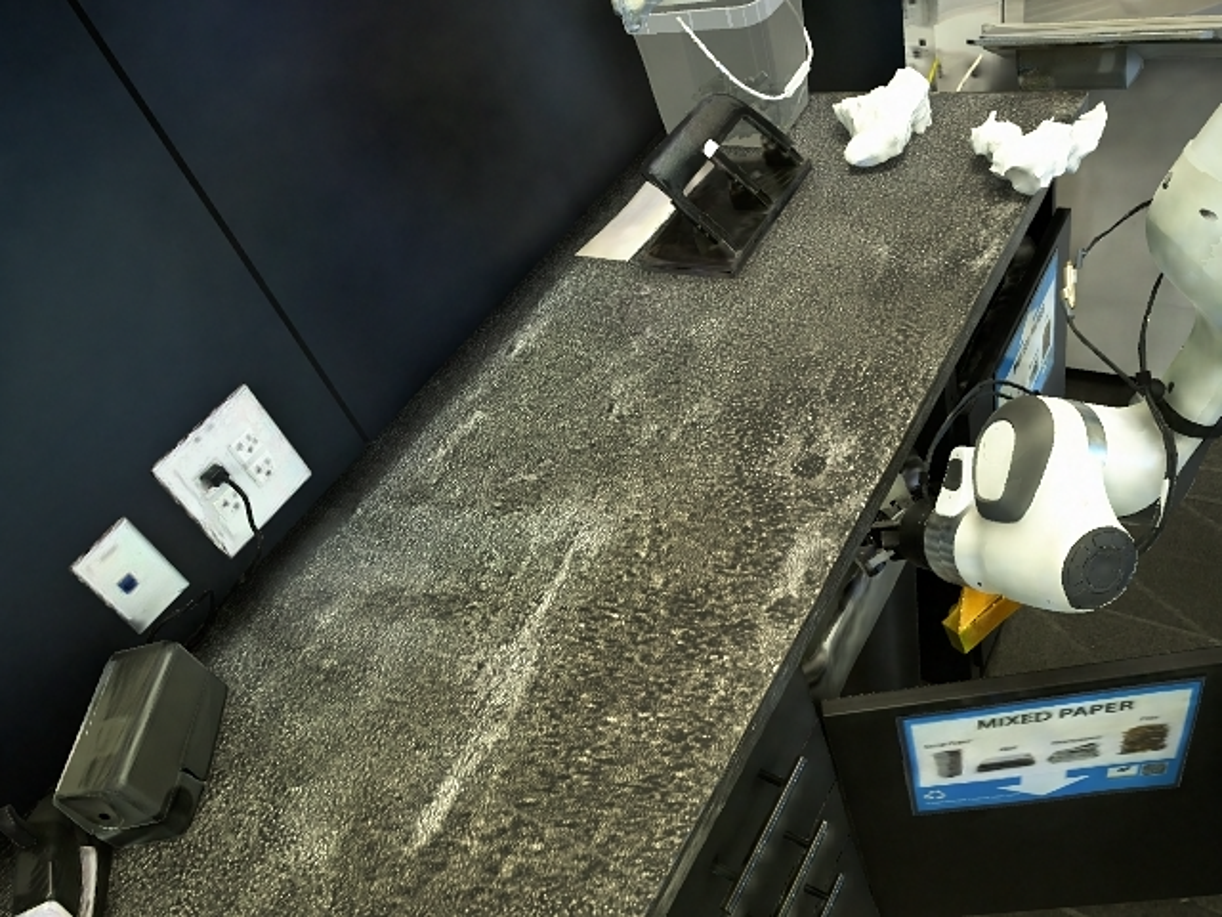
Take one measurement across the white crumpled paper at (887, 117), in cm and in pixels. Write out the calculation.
Real span ≈ 11.6 cm
Opposite edges: (851, 137), (927, 95)
Apparent span = √((927 - 851)² + (137 - 95)²) = 87 px
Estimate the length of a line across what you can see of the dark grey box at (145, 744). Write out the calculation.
Real span ≈ 12.3 cm
Opposite edges: (84, 720), (209, 770)
Apparent span = √((209 - 84)² + (770 - 720)²) = 135 px
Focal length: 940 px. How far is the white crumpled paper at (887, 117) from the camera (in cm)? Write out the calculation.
Distance from the camera = focal length · real span / apparent span = 940 · 11.6 / 87 = 125.3 cm
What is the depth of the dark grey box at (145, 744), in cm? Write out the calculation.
Distance from the camera = focal length · real span / apparent span = 940 · 12.3 / 135 = 85.6 cm
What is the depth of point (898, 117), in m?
1.284
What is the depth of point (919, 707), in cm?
95.1
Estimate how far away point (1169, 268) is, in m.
0.674
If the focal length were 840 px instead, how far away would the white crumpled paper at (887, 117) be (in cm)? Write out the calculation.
Distance from the camera = focal length · real span / apparent span = 840 · 11.6 / 87 = 112.0 cm
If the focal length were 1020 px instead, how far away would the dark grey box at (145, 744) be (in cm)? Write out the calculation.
Distance from the camera = focal length · real span / apparent span = 1020 · 12.3 / 135 = 92.9 cm
